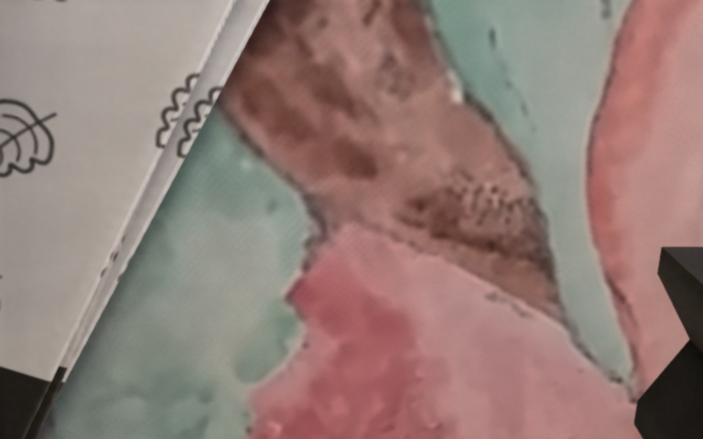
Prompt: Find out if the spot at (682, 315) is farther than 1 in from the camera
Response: Yes

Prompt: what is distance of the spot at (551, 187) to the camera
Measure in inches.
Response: 5.7 in

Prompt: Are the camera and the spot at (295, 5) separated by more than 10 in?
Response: No

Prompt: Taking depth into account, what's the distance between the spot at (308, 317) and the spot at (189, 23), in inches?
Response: 2.4 in

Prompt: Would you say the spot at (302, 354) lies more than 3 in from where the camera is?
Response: Yes

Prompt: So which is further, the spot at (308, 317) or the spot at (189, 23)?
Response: The spot at (308, 317)

